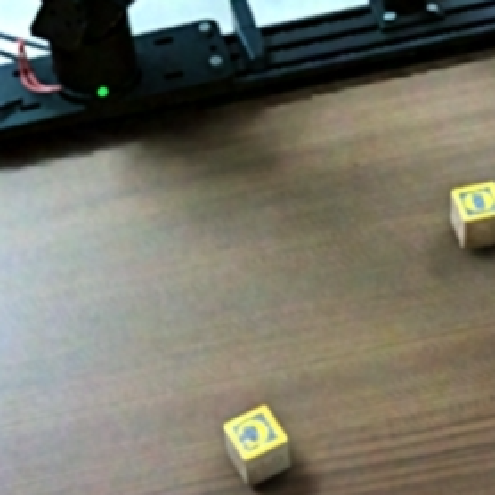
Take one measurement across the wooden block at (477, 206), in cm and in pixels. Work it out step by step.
True size ≈ 4.1 cm
Edge pixels: (473, 186), (485, 245)
Apparent size = √((485 - 473)² + (245 - 186)²) = 60 px
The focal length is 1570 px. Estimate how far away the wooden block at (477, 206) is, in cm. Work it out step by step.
Distance from the camera = focal length × true size / apparent size = 1570 × 4.1 / 60 = 107.3 cm
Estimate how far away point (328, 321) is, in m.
1.045
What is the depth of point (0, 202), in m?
1.147
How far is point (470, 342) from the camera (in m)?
1.023
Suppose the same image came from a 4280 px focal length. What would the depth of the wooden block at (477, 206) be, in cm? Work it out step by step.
Distance from the camera = focal length × true size / apparent size = 4280 × 4.1 / 60 = 292.5 cm
